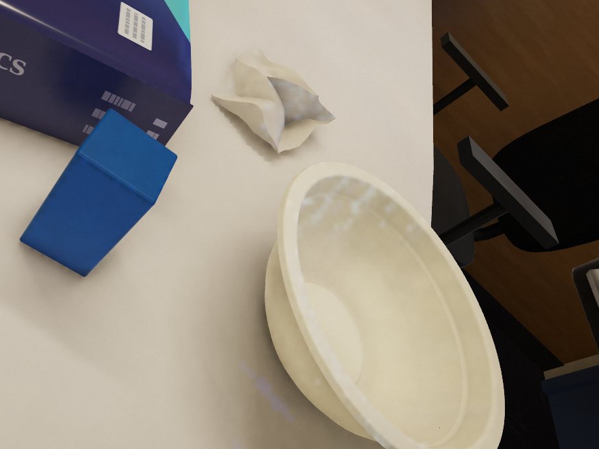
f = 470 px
Am I right that the blue rectangular block is wider than 0.04m?
No
